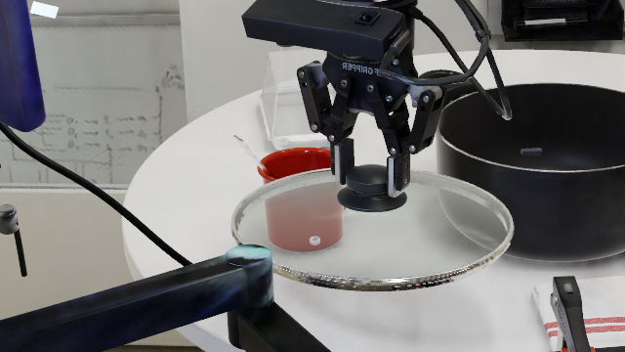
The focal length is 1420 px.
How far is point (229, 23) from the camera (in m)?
2.421
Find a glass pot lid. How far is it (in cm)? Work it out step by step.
Position in the image: (307, 247)
Endpoints: (230, 227), (513, 227)
Apparent size = 513 - 230 = 283 px
Physical size ~ 24.4 cm
Distance from the camera = focal length * physical size / apparent size = 1420 * 24.4 / 283 = 122.4 cm
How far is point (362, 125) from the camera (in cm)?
174.0
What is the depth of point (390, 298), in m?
1.339
